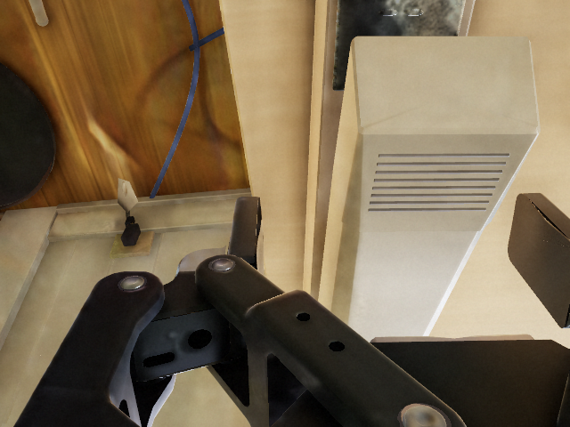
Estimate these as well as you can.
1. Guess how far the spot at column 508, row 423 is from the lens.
The depth is 3.2 in.
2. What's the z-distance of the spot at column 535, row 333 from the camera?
Close to 9.1 in.
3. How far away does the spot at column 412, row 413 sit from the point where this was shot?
I'd say 2.9 in.
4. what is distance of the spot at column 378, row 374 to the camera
3.2 in from the camera.
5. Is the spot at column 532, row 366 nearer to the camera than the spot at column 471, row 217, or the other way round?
The closer one is the spot at column 532, row 366.
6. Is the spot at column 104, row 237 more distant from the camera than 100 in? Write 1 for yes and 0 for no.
0
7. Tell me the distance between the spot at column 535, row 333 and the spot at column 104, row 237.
37.4 in
